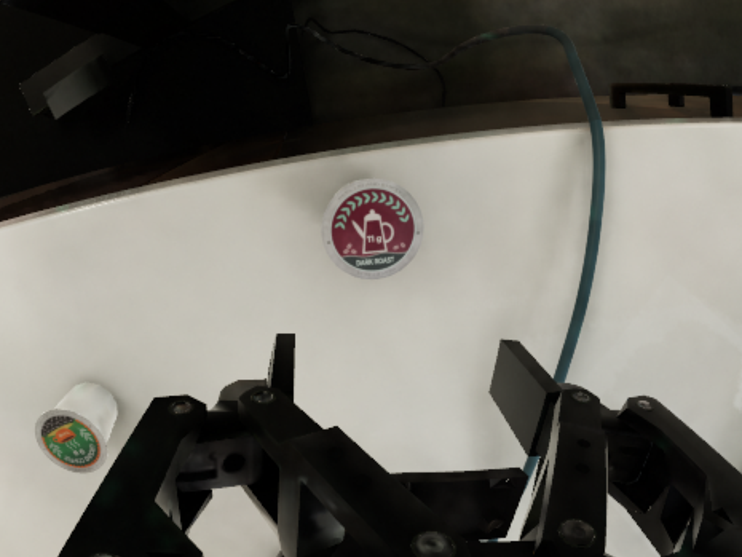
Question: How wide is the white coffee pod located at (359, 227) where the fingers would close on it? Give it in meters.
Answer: About 0.051 m

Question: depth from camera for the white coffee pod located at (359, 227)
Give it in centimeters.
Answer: About 24.2 cm

